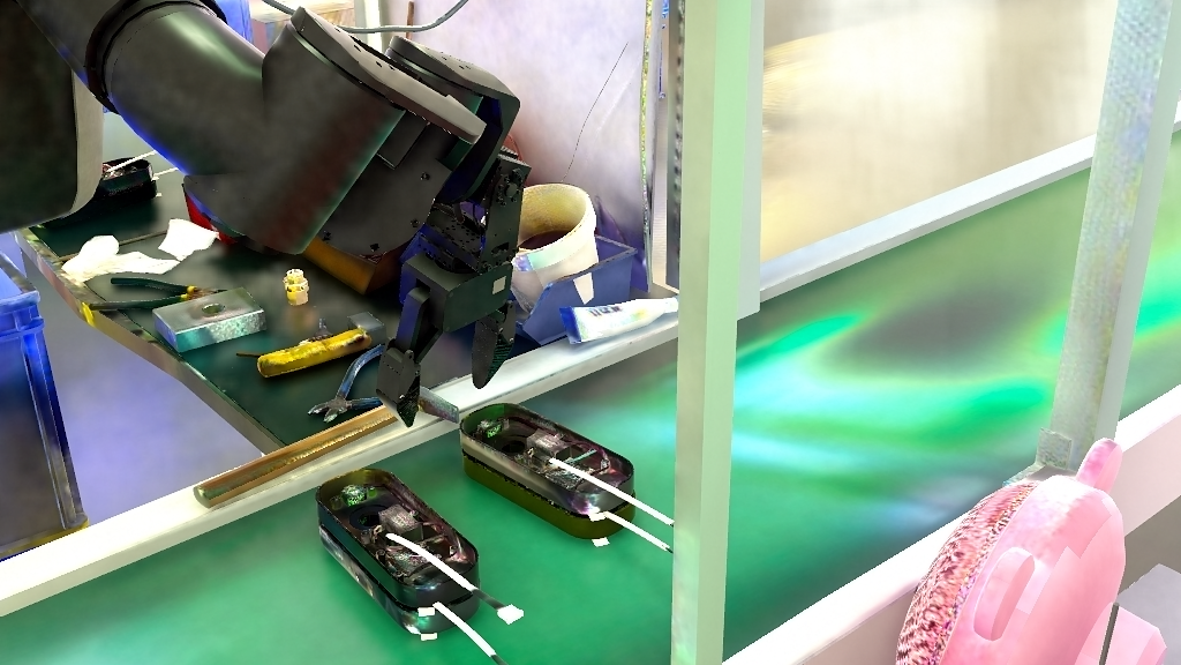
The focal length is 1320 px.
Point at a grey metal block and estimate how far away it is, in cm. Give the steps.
Pixel: (239, 312)
Edges: (160, 332), (260, 307)
Size in the image = √((260 - 160)² + (332 - 307)²) = 103 px
True size ≈ 11.3 cm
Distance from the camera = focal length · true size / size in the image = 1320 · 11.3 / 103 = 144.8 cm
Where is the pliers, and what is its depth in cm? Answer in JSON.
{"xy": [102, 306], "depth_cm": 154.7}
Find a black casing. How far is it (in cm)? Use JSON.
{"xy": [416, 566], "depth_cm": 103.2}
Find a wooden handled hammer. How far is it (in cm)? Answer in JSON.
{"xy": [232, 488], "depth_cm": 115.0}
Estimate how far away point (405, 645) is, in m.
1.004
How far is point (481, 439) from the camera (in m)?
1.215
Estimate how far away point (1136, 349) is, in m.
1.424
